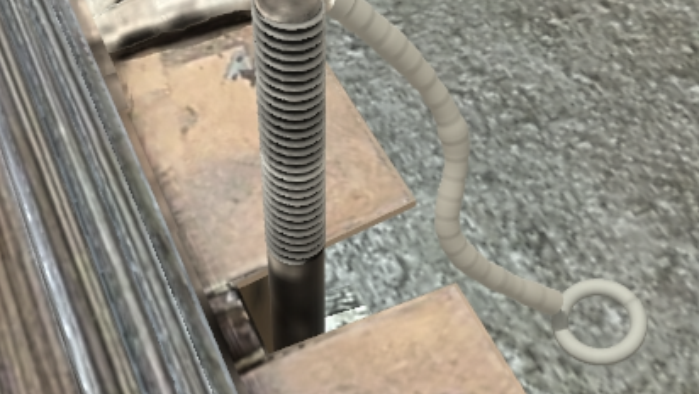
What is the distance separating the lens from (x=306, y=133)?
0.210 metres

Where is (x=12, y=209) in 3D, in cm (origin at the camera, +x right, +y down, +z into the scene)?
(-5.0, 0.2, 17.8)

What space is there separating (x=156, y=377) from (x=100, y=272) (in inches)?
0.90

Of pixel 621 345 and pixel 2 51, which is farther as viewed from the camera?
pixel 621 345

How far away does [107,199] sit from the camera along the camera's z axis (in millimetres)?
216

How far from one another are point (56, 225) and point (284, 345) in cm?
8.3

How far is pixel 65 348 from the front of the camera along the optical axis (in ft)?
0.532

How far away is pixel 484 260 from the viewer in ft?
1.222

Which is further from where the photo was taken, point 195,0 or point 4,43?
point 195,0

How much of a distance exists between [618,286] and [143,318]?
9.76 inches

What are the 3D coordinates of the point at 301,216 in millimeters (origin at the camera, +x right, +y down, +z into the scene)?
(-9, 4, 227)

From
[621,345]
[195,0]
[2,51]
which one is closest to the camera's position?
[2,51]

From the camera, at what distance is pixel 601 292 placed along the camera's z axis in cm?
40.7

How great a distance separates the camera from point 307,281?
0.242 meters

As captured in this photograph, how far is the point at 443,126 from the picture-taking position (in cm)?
34.5

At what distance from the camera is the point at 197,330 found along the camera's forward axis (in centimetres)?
20.6
